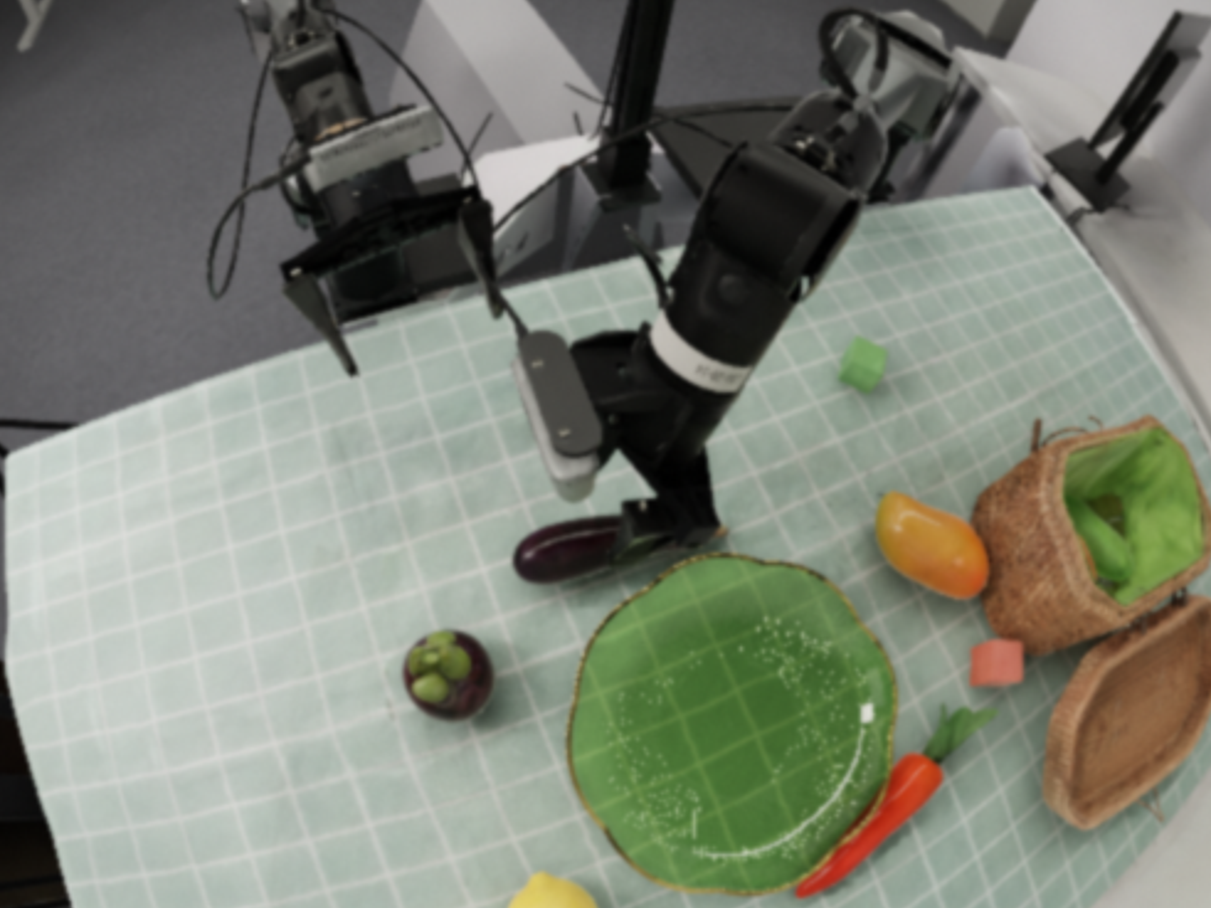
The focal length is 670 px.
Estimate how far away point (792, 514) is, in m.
0.524
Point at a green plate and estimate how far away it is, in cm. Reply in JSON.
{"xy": [681, 704], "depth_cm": 45.0}
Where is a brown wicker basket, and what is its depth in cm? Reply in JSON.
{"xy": [1108, 694], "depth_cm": 39.4}
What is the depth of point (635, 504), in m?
0.359
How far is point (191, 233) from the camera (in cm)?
162.2
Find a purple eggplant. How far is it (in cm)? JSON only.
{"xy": [578, 558], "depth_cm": 46.0}
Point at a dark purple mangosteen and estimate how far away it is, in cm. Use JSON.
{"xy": [442, 677], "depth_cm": 40.7}
